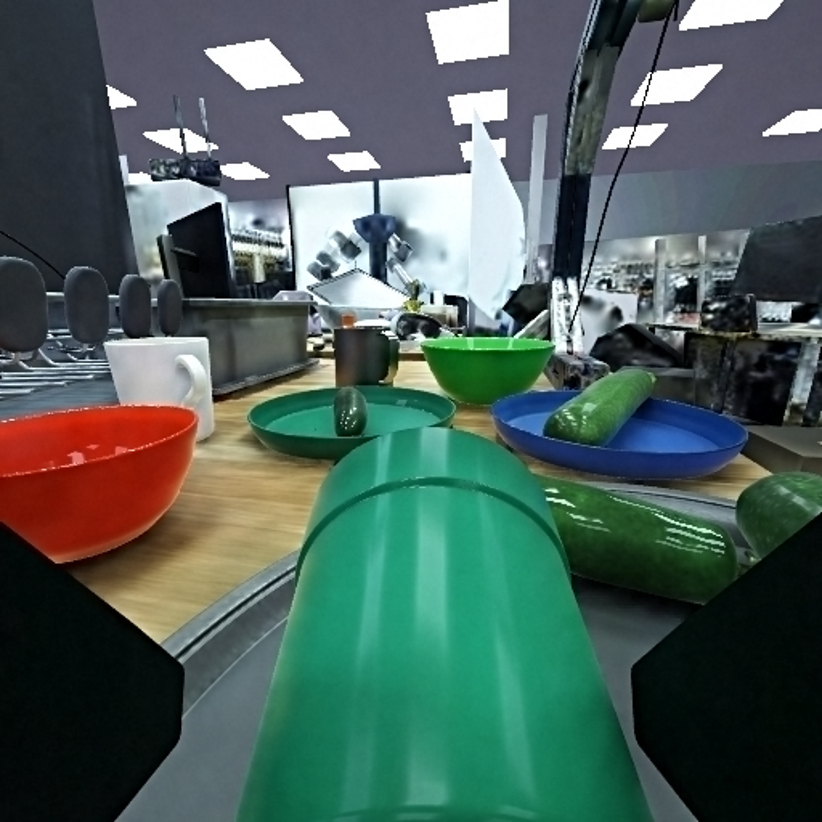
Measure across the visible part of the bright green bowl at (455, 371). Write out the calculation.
Actual size ≈ 12.0 cm
Edges: (432, 371), (542, 371)
Apparent size = 542 - 432 = 110 px
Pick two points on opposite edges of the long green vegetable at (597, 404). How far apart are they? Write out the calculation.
Actual size ≈ 3.8 cm
Edges: (584, 391), (621, 427)
Apparent size = sqrt((621 - 584)^2 + (427 - 391)^2) = 52 px
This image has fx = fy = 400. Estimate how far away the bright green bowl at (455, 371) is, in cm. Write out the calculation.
Depth = focal length * actual size / apparent size = 400 * 12.0 / 110 = 43.6 cm
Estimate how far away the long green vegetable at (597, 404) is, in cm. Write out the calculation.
Depth = focal length * actual size / apparent size = 400 * 3.8 / 52 = 29.2 cm
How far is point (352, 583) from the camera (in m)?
0.07
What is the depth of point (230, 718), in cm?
10.9
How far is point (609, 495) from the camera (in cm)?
15.6
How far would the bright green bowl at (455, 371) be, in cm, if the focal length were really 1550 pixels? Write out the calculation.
Depth = focal length * actual size / apparent size = 1550 * 12.0 / 110 = 169.1 cm
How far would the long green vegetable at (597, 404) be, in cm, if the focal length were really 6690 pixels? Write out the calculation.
Depth = focal length * actual size / apparent size = 6690 * 3.8 / 52 = 488.9 cm
